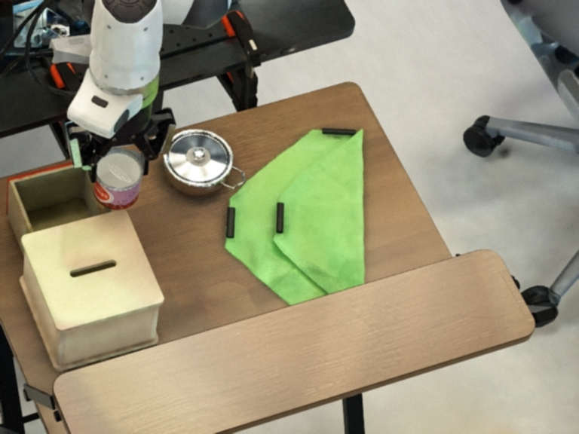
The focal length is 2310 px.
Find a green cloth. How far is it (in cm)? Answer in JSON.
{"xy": [290, 245], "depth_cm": 321.7}
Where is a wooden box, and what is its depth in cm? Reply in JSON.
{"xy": [64, 224], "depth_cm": 307.6}
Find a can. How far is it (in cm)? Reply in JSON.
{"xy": [125, 202], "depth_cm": 306.7}
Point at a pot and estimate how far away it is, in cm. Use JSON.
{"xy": [178, 184], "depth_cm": 324.4}
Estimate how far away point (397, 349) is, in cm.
300.4
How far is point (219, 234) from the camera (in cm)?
322.6
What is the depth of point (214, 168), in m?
3.25
